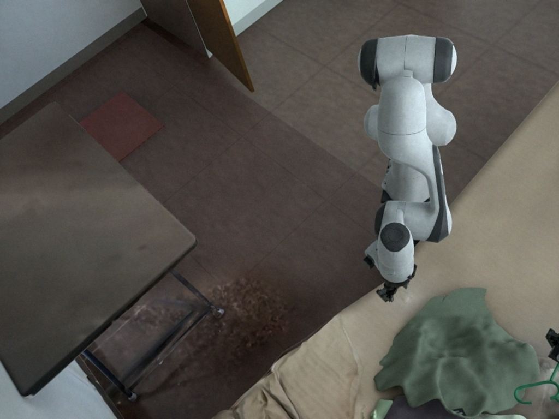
### How far does the grey-green shirt at pixel [482, 361] lie from the point of view of this shot?
4.8 feet

### How far does the table at pixel [97, 271] lie from the point of view of this shot?
5.2 feet

### How far does the cupboard door at pixel [219, 37] lie from the point of view of this shot?
8.9 feet

